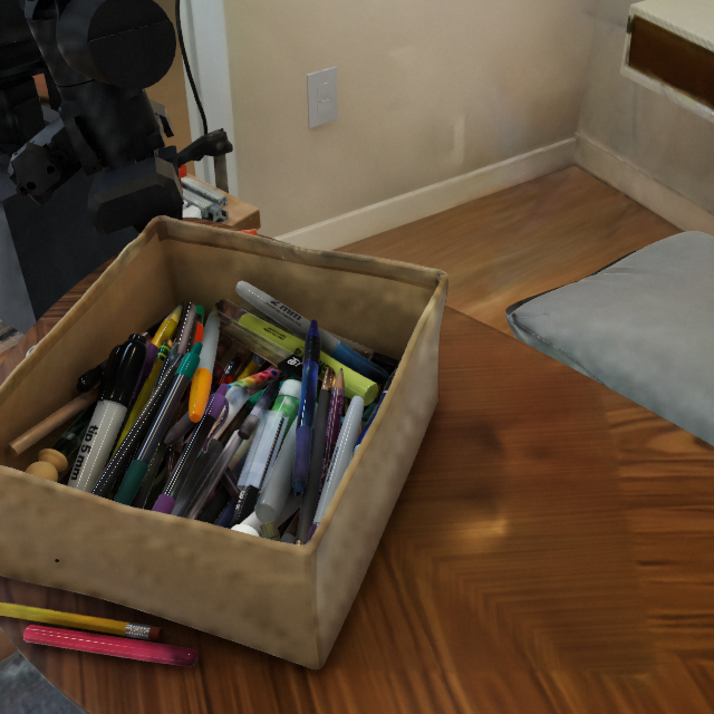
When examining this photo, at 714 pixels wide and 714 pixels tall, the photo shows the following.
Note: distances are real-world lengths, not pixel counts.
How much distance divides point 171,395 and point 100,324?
6.7cm

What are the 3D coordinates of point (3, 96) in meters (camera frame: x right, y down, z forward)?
(-0.318, -0.235, 0.884)

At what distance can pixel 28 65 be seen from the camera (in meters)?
0.904

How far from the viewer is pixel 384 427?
52.1cm

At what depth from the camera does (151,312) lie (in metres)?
0.667

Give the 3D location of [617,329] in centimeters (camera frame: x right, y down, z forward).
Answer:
(28.1, -2.9, 105.8)

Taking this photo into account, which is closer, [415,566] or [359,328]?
[415,566]

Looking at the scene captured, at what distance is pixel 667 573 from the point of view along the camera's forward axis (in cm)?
56.3

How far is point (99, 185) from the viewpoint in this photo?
66.2 cm

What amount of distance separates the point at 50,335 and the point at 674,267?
0.831 meters

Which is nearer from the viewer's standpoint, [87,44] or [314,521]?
[314,521]

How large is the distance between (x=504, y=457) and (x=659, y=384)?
0.442 metres

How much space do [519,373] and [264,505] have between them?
0.240 meters

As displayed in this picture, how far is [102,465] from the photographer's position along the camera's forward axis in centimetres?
57.2

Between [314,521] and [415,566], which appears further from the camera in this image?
[415,566]

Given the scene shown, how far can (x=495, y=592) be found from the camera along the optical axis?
0.554m

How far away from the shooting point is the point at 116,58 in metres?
0.601
